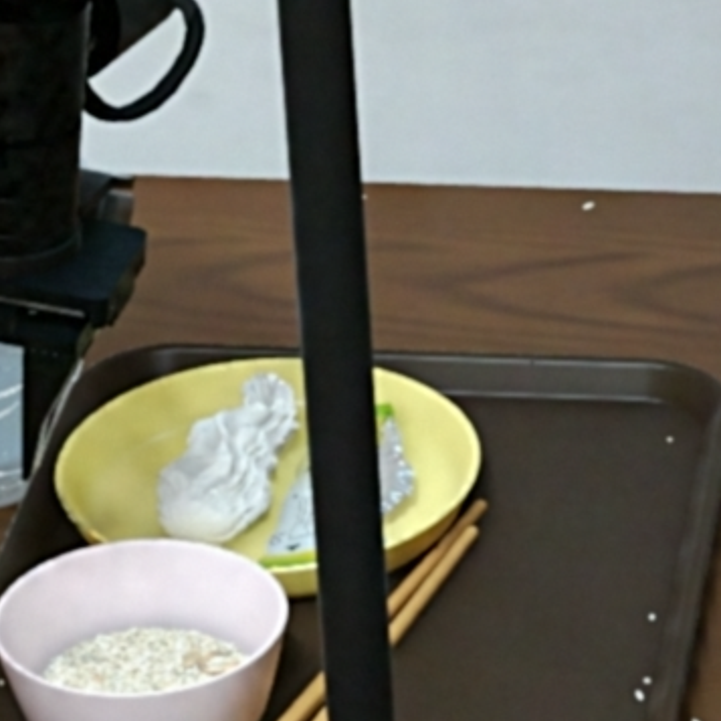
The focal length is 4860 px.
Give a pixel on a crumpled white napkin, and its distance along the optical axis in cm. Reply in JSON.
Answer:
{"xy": [249, 443], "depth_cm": 211.7}

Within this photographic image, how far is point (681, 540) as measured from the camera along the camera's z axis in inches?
81.58

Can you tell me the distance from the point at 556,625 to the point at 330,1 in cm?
60.7

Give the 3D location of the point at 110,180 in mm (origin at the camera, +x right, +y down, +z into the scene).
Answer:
(-99, -71, 1915)

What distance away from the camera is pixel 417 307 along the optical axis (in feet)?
7.472

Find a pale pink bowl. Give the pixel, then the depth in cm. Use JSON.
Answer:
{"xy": [142, 588], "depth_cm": 200.4}

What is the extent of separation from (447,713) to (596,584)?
4.51 inches

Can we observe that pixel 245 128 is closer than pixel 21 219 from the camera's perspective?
No

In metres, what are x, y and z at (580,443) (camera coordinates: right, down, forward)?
(0.097, 0.037, 2.150)

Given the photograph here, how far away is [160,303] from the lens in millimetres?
2294

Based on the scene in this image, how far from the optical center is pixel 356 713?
1.588 m

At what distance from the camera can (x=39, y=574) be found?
198.3 centimetres

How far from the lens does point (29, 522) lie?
82.26 inches

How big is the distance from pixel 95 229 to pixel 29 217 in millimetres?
55

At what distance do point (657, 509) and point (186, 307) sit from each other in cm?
29.8

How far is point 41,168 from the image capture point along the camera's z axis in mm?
1834

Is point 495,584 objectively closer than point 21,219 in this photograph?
No

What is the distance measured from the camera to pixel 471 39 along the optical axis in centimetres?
234.9
